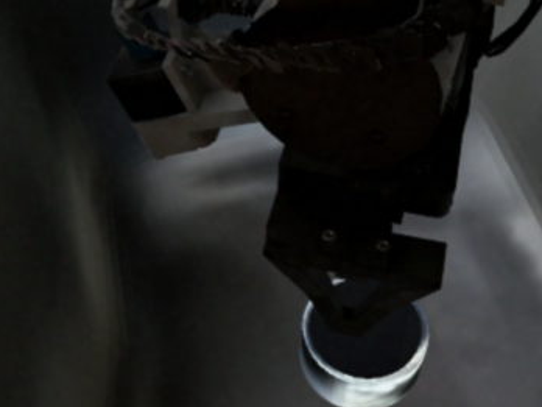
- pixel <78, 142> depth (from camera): 20.4 inches
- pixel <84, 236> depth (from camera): 19.3 inches
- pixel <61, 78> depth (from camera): 19.3 inches
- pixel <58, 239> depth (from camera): 17.1 inches
